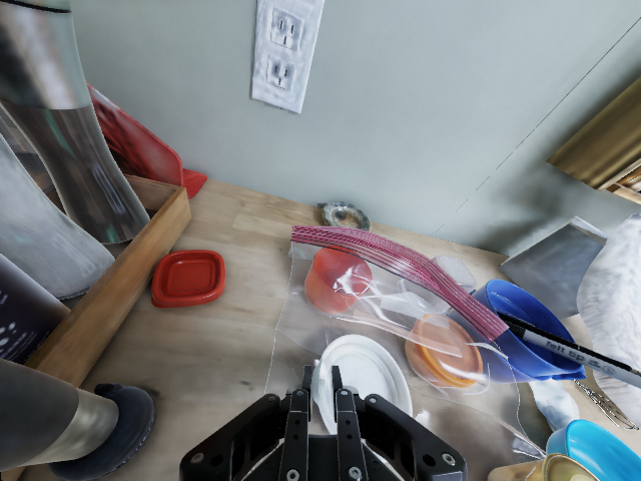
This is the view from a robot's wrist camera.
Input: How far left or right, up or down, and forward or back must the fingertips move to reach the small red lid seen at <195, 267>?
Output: 145mm left, 96mm up, 43mm forward
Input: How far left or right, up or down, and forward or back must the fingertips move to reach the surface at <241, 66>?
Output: 100mm left, 344mm up, 42mm forward
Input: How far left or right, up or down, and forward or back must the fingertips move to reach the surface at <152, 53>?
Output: 204mm left, 351mm up, 32mm forward
